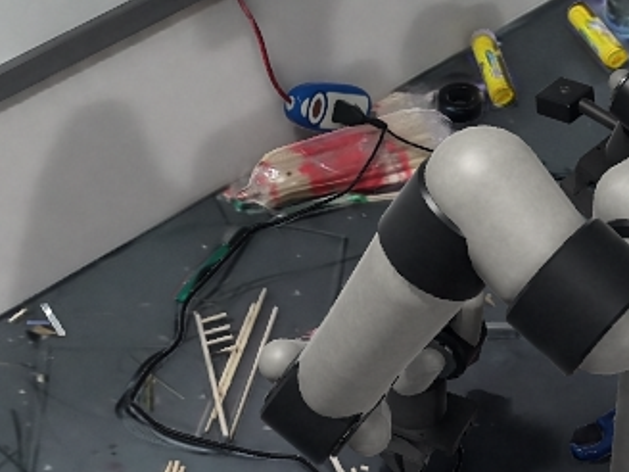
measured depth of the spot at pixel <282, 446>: 2.39 metres
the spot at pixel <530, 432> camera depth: 2.40 metres
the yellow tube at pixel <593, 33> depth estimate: 2.86 metres
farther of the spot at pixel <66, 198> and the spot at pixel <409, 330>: the spot at pixel <66, 198>
